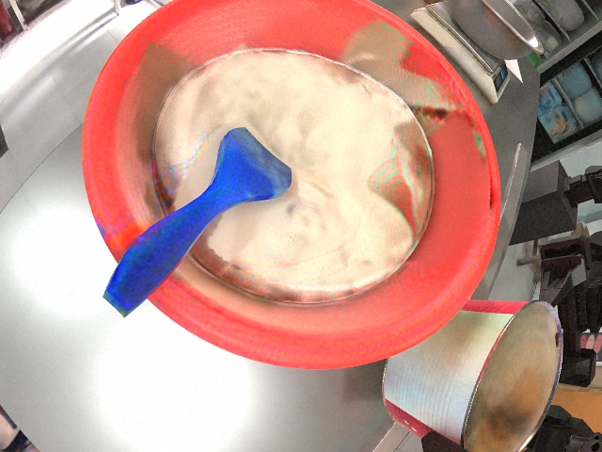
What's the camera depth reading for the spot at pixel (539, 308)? approximately 16.6 cm
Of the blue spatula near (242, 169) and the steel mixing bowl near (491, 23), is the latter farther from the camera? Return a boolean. true
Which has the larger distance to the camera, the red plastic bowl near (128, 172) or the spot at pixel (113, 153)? the red plastic bowl near (128, 172)
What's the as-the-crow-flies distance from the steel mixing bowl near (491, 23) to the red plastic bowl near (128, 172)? approximately 57.1 cm
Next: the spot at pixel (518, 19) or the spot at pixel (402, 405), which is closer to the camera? the spot at pixel (402, 405)
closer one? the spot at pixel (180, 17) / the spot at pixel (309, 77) the spot at pixel (180, 17)
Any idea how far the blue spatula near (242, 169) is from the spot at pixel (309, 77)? approximately 13.7 cm
